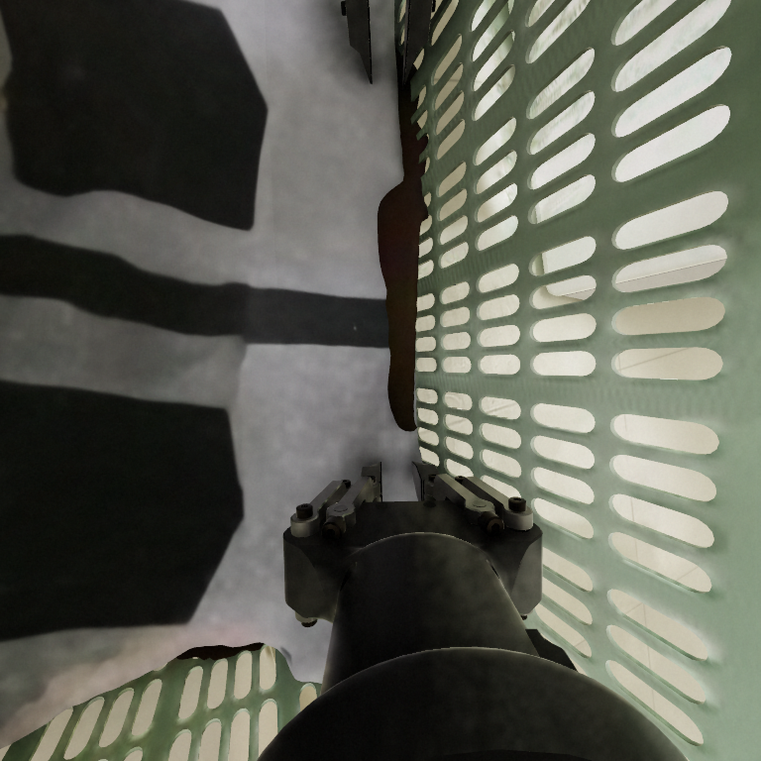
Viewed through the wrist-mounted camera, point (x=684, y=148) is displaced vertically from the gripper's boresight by 24.1 cm up.
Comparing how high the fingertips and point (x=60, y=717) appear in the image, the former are higher.
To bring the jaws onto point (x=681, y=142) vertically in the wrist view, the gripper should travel 24.6 cm up.
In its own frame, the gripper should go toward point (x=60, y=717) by 27.1 cm left and 21.5 cm down.
